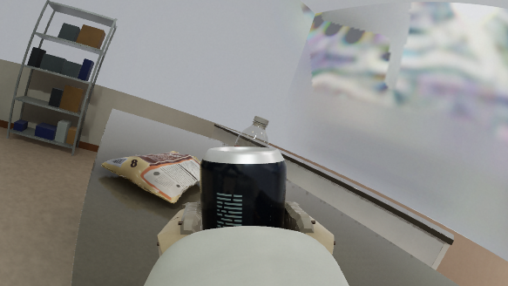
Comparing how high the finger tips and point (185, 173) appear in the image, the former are lower.
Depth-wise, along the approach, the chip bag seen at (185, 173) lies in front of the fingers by 11.1 inches.
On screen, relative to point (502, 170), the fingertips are lower.
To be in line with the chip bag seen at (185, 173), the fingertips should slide 4.2 inches left.
